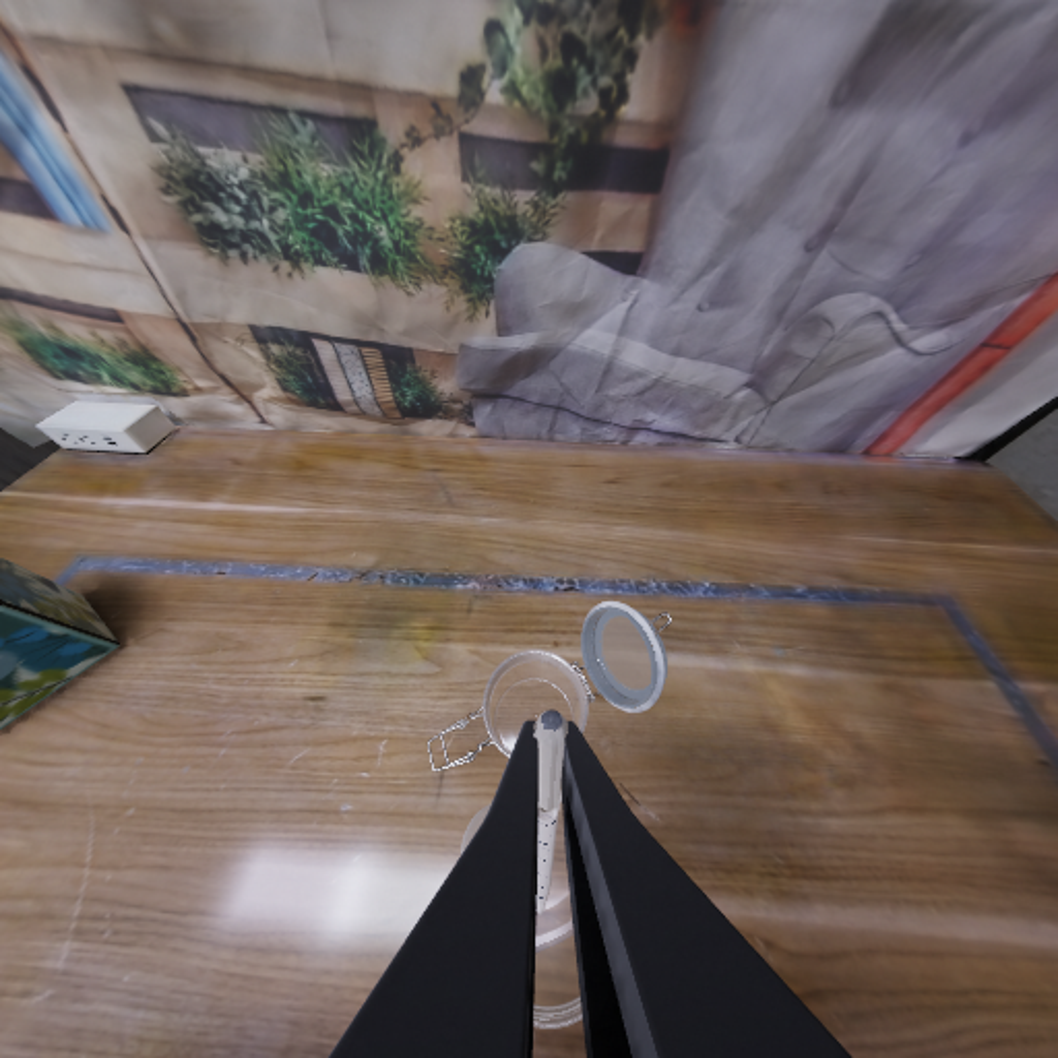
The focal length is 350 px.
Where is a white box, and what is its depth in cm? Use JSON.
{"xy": [108, 428], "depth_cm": 52.5}
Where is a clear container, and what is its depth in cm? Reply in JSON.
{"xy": [554, 685], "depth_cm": 34.8}
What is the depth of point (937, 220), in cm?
33.2
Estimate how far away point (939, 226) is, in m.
0.34
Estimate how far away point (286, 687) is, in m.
0.35
